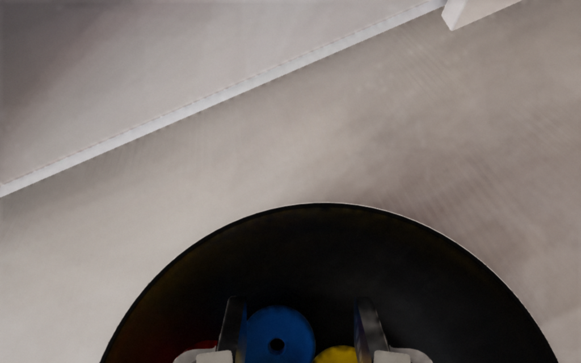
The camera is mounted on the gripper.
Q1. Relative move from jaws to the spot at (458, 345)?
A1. Right: 7.1 centimetres / down: 3.1 centimetres / forward: 2.3 centimetres

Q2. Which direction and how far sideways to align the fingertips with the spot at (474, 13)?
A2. Right: 7.2 centimetres

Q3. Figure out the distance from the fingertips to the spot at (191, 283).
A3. Approx. 5.1 centimetres

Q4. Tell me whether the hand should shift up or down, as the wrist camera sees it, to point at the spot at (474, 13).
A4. Up

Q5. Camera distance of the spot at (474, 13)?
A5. Approx. 19.4 centimetres

